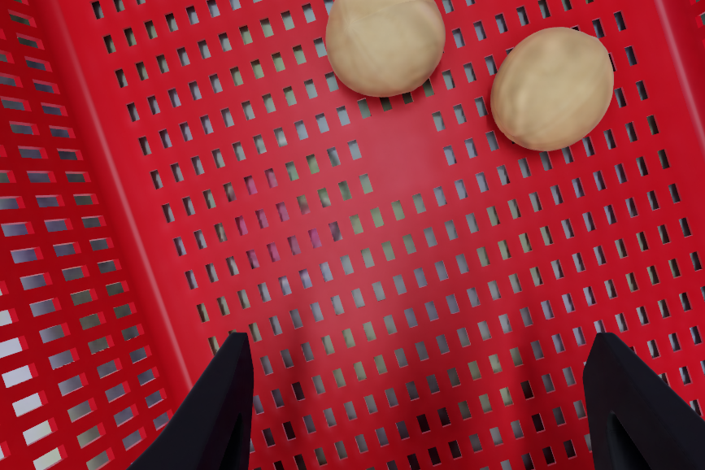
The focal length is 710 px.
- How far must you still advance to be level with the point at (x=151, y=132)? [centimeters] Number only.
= 11.2
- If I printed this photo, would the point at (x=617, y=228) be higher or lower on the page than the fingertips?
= Higher.
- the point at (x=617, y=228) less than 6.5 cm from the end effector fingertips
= No.
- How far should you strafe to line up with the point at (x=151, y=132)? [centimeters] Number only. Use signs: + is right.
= -8.1
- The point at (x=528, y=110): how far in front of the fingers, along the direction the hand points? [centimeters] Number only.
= 8.8
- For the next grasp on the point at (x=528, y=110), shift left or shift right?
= right
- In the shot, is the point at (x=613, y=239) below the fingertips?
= No.
